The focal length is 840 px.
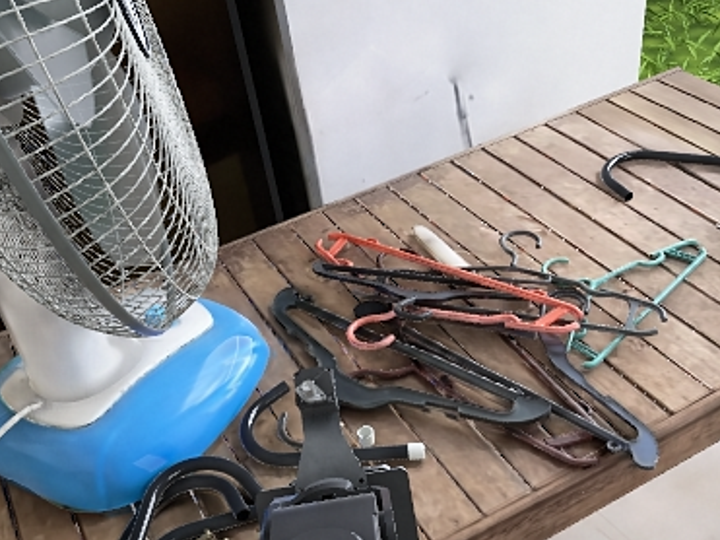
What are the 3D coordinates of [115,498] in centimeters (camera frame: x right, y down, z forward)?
(-21.1, 19.8, 70.9)

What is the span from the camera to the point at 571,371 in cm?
76.9

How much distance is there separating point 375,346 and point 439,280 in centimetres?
13.0

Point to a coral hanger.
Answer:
[515, 321]

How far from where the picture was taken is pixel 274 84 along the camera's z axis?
119.4 centimetres

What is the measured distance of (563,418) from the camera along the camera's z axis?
726mm

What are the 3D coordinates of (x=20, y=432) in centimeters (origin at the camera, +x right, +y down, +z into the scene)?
(-29.7, 14.4, 72.8)

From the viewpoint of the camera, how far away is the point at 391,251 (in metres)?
0.952

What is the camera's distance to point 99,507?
0.709 m

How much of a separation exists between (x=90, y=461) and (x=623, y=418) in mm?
462

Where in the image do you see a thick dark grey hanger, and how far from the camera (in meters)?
[389, 395], 0.770 meters

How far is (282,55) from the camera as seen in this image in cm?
118.1

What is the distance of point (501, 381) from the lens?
767 millimetres

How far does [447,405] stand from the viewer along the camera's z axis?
74.7 cm

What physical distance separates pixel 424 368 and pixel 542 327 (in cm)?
12.0

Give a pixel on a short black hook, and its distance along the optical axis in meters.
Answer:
[152,496], 0.694 meters
